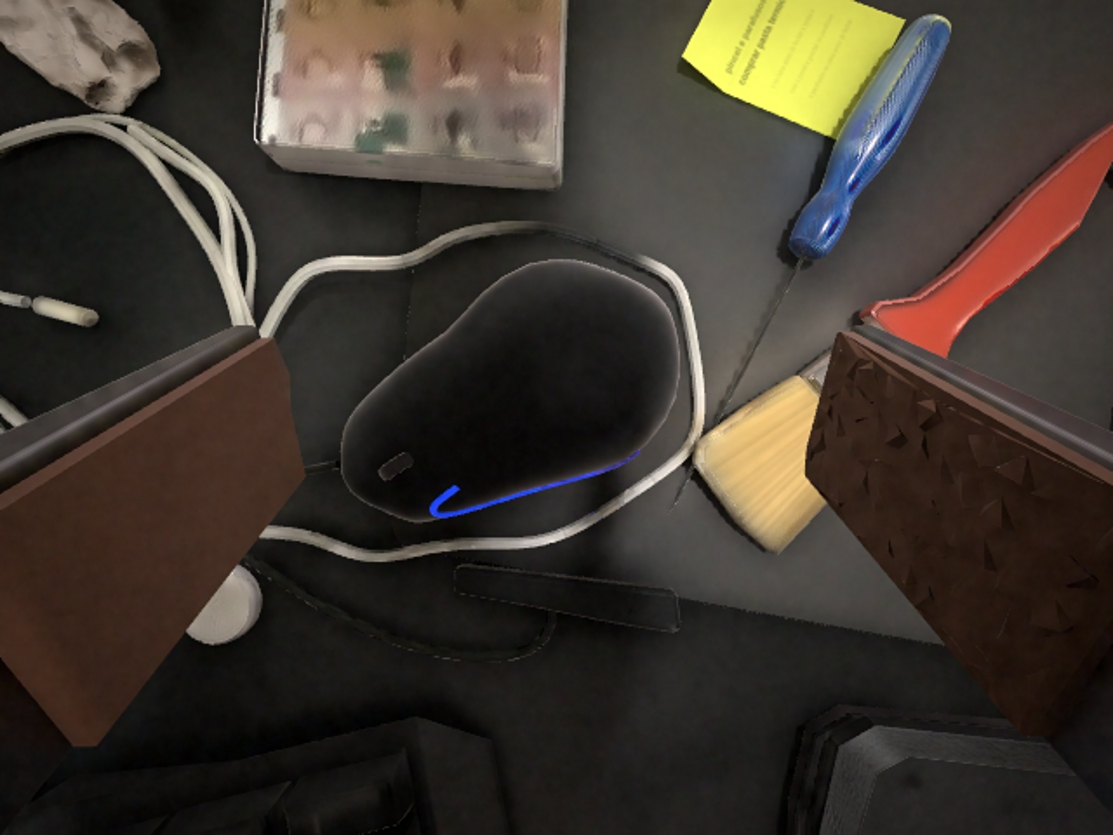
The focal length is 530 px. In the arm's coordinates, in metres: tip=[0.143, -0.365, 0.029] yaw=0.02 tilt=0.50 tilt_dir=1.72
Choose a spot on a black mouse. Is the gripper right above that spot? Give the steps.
Black mouse: pixel (552, 414)
Spot straight below the gripper: (568, 424)
Offset right in the picture ≈ -0.004 m
Offset up in the picture ≈ 0.002 m
Picture right, in the arm's axes = (cos(yaw), sin(yaw)) = (cos(0.02), sin(0.02)) = (1.000, 0.020)
Picture up, in the arm's axes = (-sin(yaw), cos(yaw)) = (-0.020, 1.000)
Move = offset right × picture right + offset up × picture up = -0.004 × (1.000, 0.020) + 0.002 × (-0.020, 1.000) = (-0.004, 0.002) m
Target = tip + move = (0.143, -0.365) + (-0.004, 0.002) = (0.139, -0.363) m
Length of the move = √((-0.004)² + 0.002²) = 0.004 m
Lined up (within 0.02 m)? 0.004 < 0.02, so yes
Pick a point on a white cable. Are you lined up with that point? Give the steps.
White cable: pixel (279, 308)
Spot straight below the gripper: (568, 424)
Offset right in the picture ≈ -0.102 m
Offset up in the picture ≈ 0.043 m
Picture right, in the arm's axes = (cos(yaw), sin(yaw)) = (cos(0.02), sin(0.02)) = (1.000, 0.020)
Picture up, in the arm's axes = (-sin(yaw), cos(yaw)) = (-0.020, 1.000)
Move = offset right × picture right + offset up × picture up = -0.102 × (1.000, 0.020) + 0.043 × (-0.020, 1.000) = (-0.103, 0.041) m
Target = tip + move = (0.143, -0.365) + (-0.103, 0.041) = (0.040, -0.324) m
Length of the move = √((-0.103)² + 0.041²) = 0.111 m
Lined up (within 0.02 m)? 0.111 ≥ 0.02, so no
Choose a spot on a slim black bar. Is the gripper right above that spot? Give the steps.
Slim black bar: pixel (642, 599)
Spot straight below the gripper: (568, 424)
Offset right in the picture ≈ 0.024 m
Offset up in the picture ≈ -0.057 m
Picture right, in the arm's axes = (cos(yaw), sin(yaw)) = (cos(0.02), sin(0.02)) = (1.000, 0.020)
Picture up, in the arm's axes = (-sin(yaw), cos(yaw)) = (-0.020, 1.000)
Move = offset right × picture right + offset up × picture up = 0.024 × (1.000, 0.020) + (-0.057) × (-0.020, 1.000) = (0.025, -0.057) m
Target = tip + move = (0.143, -0.365) + (0.025, -0.057) = (0.168, -0.422) m
Length of the move = √(0.025² + (-0.057)²) = 0.062 m
Lined up (within 0.02 m)? 0.062 ≥ 0.02, so no
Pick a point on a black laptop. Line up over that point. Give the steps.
Black laptop: pixel (802, 806)
Spot straight below the gripper: (568, 424)
Offset right in the picture ≈ 0.074 m
Offset up in the picture ≈ -0.122 m
Picture right, in the arm's axes = (cos(yaw), sin(yaw)) = (cos(0.02), sin(0.02)) = (1.000, 0.020)
Picture up, in the arm's axes = (-sin(yaw), cos(yaw)) = (-0.020, 1.000)
Move = offset right × picture right + offset up × picture up = 0.074 × (1.000, 0.020) + (-0.122) × (-0.020, 1.000) = (0.076, -0.121) m
Target = tip + move = (0.143, -0.365) + (0.076, -0.121) = (0.219, -0.486) m
Length of the move = √(0.076² + (-0.121)²) = 0.143 m
Already lined up (within 0.02 m)? 0.143 ≥ 0.02, so no
